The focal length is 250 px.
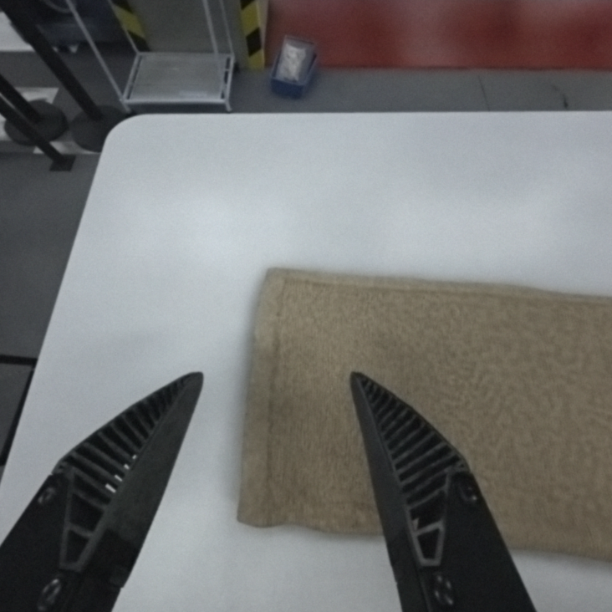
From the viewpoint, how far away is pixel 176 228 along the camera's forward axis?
0.724ft

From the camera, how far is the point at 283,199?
0.760 ft

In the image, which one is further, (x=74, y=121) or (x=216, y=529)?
(x=74, y=121)

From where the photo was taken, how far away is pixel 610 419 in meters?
0.17

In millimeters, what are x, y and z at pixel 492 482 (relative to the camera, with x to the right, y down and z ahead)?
(114, 109, 158)

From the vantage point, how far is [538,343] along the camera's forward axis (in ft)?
0.59

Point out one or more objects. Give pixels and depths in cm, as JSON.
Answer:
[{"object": "post", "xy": [93, 124], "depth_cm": 125.1}, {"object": "rack", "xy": [195, 79], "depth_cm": 130.9}, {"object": "blue bin", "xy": [295, 88], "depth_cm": 133.7}]

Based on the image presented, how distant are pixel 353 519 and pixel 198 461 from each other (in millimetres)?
103

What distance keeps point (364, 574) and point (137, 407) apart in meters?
0.17

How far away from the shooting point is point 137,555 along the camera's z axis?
8.3 cm

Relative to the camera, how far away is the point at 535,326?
0.604 ft

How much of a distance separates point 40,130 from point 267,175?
1836mm

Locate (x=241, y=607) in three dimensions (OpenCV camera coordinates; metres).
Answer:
(-0.038, 0.174, 0.147)

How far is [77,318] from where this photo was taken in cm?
19.5

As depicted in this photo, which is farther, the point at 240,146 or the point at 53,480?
the point at 240,146

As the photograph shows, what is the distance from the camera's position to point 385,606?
0.15m

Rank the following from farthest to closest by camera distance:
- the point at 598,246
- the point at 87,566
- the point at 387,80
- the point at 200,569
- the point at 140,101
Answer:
the point at 387,80 > the point at 140,101 > the point at 598,246 > the point at 200,569 > the point at 87,566

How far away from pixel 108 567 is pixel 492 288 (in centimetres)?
24.8
